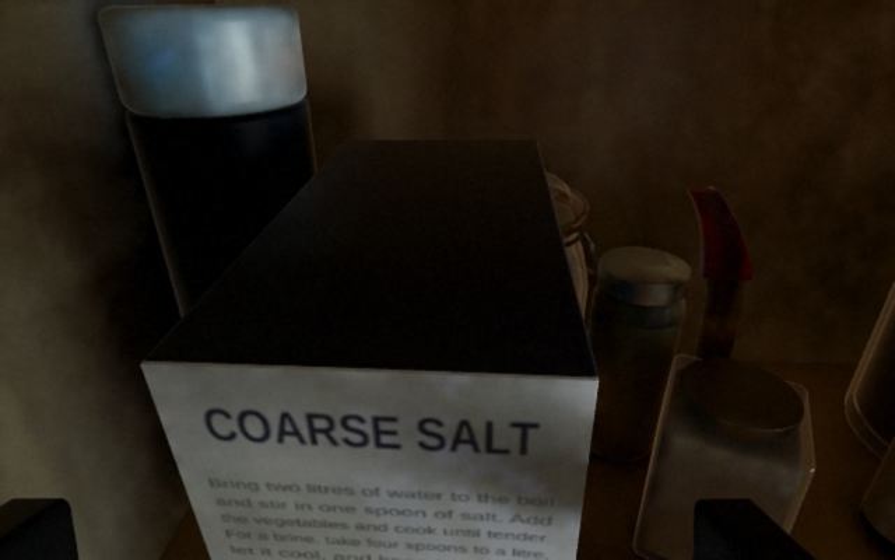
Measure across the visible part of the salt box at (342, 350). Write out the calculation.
Actual size ≈ 6.9 cm
Edge pixels: (151, 350), (591, 350)
Size in the image = 591 - 151 = 440 px
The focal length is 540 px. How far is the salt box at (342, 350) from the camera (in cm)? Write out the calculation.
Distance from the camera = focal length · actual size / size in the image = 540 · 6.9 / 440 = 8.5 cm
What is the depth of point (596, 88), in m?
0.277
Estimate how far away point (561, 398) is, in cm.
7.8
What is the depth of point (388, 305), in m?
0.095
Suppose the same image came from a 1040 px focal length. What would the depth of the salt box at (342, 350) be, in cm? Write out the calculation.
Distance from the camera = focal length · actual size / size in the image = 1040 · 6.9 / 440 = 16.3 cm
